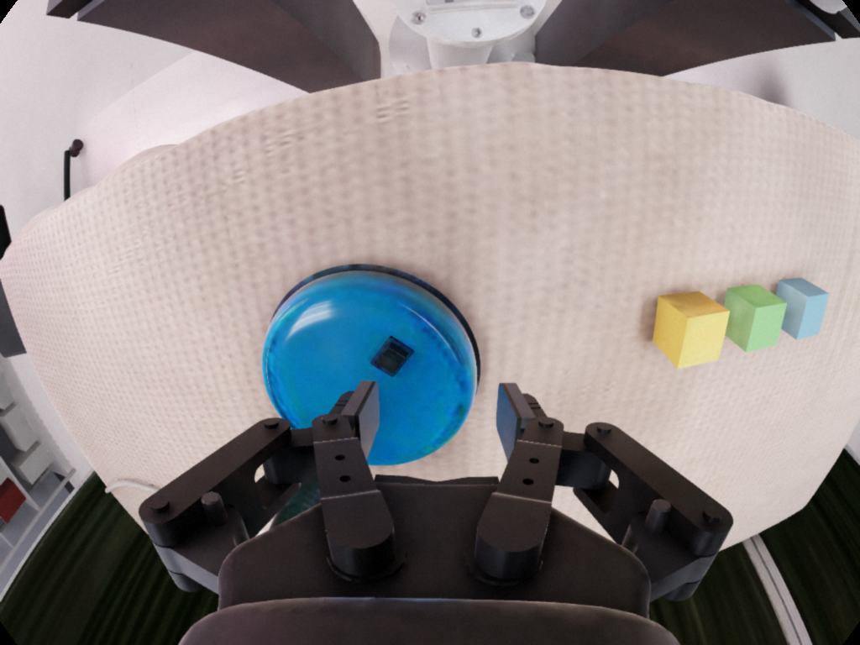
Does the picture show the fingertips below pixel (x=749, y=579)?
No.
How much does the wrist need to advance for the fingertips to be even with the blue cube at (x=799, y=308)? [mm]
The blue cube at (x=799, y=308) lies ahead of the gripper tips, along the gripper axis, by 30 millimeters.
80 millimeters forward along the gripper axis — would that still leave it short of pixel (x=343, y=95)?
no
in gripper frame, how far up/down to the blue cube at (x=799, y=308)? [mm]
For the arm to point straight at the blue cube at (x=799, y=308), its up/down shift in the tool frame is 42 millimeters up.
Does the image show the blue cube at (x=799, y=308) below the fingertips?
No.
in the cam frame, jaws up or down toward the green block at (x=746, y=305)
Pointing the TCP at the green block at (x=746, y=305) means moving it in the image up.
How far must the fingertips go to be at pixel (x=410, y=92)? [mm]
The gap from the gripper tips to pixel (x=410, y=92) is around 154 millimeters.
